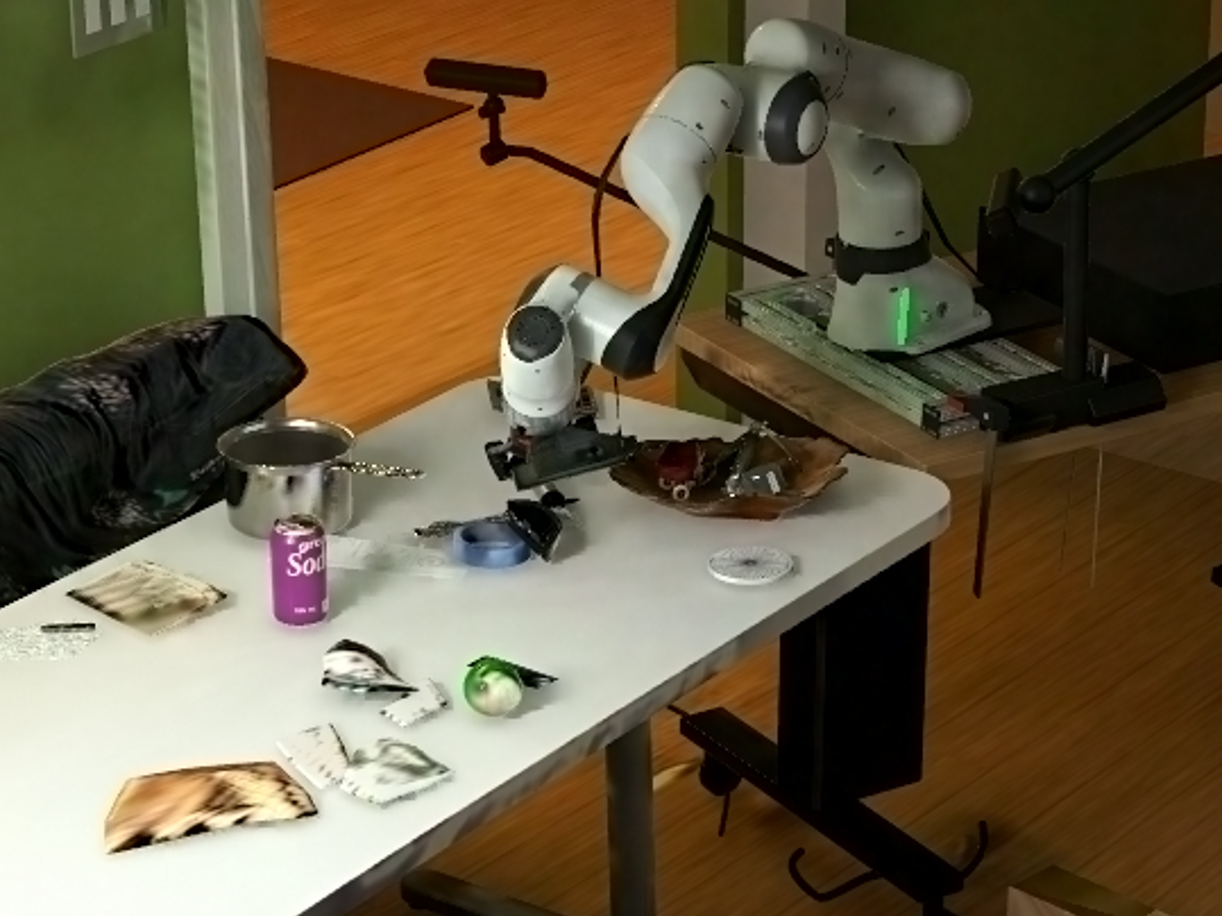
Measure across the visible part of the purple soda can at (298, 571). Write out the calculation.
Actual span ≈ 13.3 cm
Edge pixels: (296, 512), (301, 625)
Span in the image = sqrt((301 - 296)^2 + (625 - 512)^2) = 113 px
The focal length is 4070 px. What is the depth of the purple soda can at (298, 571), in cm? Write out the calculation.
Depth = focal length * actual span / span in the image = 4070 * 13.3 / 113 = 479.0 cm
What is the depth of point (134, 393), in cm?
557.0
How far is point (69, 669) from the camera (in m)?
4.679
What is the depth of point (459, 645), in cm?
472.3
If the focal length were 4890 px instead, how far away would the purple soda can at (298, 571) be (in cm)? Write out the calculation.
Depth = focal length * actual span / span in the image = 4890 * 13.3 / 113 = 575.5 cm
